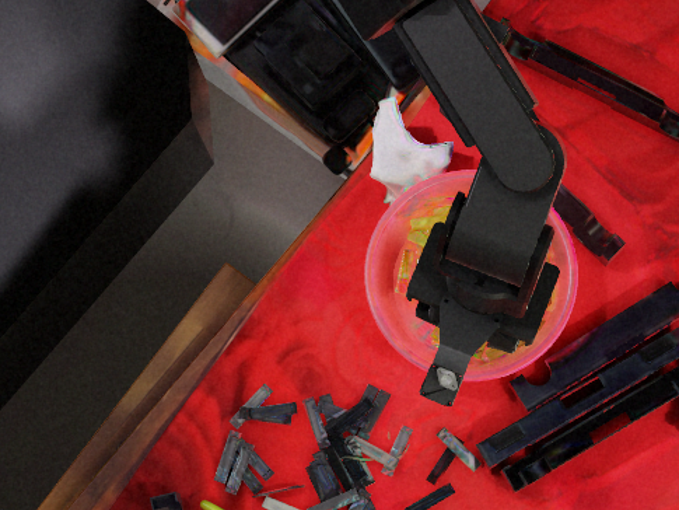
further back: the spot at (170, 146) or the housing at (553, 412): spot at (170, 146)
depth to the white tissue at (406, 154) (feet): 6
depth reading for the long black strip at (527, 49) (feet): 6
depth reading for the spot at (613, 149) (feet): 6
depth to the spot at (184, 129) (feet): 7
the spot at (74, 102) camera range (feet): 7
